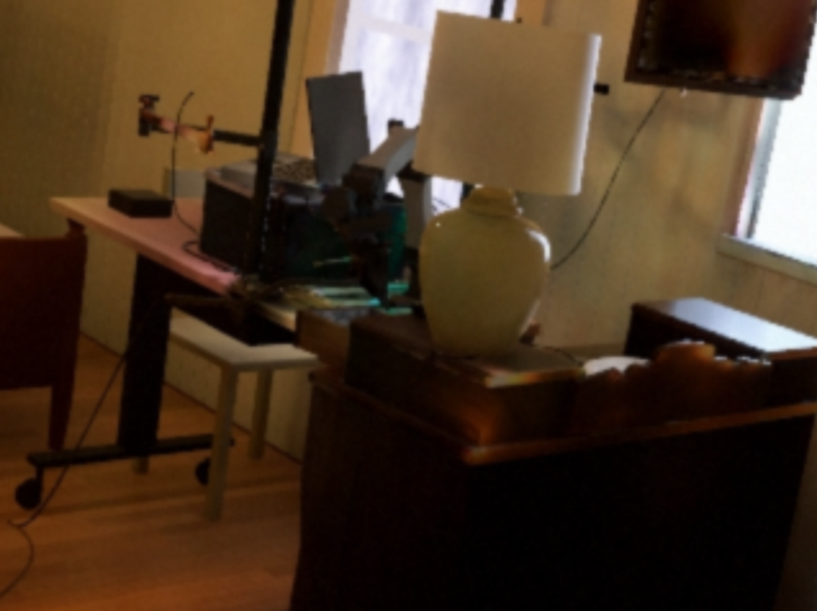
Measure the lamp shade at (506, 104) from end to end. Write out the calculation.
Physical span ≈ 27.5 cm
Edges: (494, 187), (520, 18)
Apparent span = sqrt((520 - 494)^2 + (187 - 18)^2) = 171 px
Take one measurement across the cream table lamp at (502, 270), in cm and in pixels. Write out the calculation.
Physical span ≈ 22.3 cm
Edges: (419, 270), (549, 270)
Apparent span = 549 - 419 = 130 px
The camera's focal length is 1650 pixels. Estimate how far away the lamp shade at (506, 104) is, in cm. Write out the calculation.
Depth = focal length * physical span / apparent span = 1650 * 27.5 / 171 = 265.4 cm
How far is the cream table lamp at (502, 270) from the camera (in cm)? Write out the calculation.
Depth = focal length * physical span / apparent span = 1650 * 22.3 / 130 = 283.0 cm
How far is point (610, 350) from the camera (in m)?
3.600
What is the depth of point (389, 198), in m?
3.971
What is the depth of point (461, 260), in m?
2.786
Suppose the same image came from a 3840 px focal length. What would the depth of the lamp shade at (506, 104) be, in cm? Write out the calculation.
Depth = focal length * physical span / apparent span = 3840 * 27.5 / 171 = 617.5 cm
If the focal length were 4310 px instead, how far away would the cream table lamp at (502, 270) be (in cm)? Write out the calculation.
Depth = focal length * physical span / apparent span = 4310 * 22.3 / 130 = 739.3 cm
